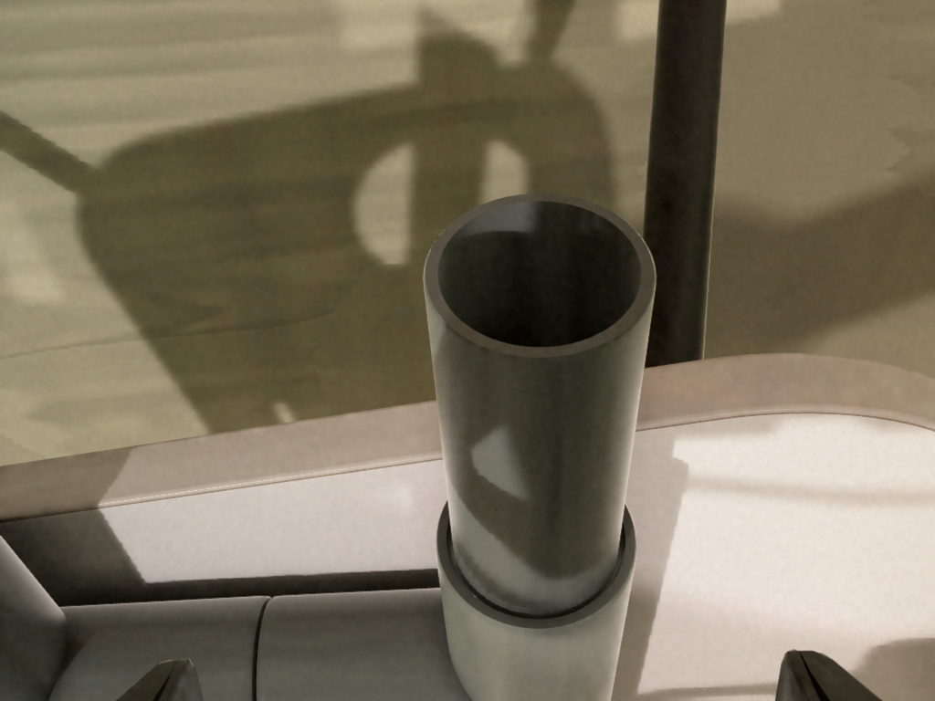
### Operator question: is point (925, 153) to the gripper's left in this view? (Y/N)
N

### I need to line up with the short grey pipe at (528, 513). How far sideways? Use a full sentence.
Measured sideways from the fingers, the position of the short grey pipe at (528, 513) is 0.7 cm right.

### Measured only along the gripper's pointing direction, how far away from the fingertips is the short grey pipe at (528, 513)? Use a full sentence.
Along where the gripper points, the separation between its tips and the short grey pipe at (528, 513) is 3.8 cm.

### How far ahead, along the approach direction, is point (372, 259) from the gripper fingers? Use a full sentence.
The axial distance from the jaws to point (372, 259) is 38.2 cm.

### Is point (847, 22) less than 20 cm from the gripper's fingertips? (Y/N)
N

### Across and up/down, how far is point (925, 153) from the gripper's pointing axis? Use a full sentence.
It's 20.1 cm right and 5.3 cm down in the gripper's frame.

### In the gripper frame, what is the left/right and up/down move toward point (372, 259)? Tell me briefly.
It's 4.6 cm left and 10.9 cm down.

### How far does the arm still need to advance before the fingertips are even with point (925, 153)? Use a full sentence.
Projected onto the approach axis, the distance from the fingertips to point (925, 153) comes to 36.8 cm.

